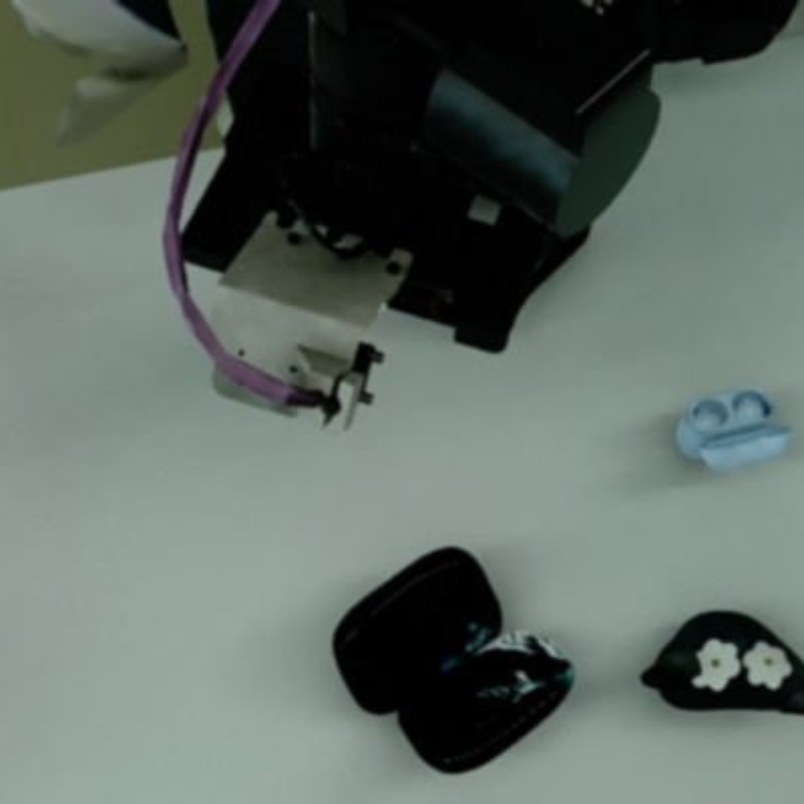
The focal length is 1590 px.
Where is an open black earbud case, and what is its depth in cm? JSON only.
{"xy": [394, 666], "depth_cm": 71.4}
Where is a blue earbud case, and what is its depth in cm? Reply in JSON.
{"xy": [760, 445], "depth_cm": 75.2}
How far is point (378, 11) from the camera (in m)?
0.51
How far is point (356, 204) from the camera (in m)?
0.61
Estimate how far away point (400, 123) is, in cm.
57.2
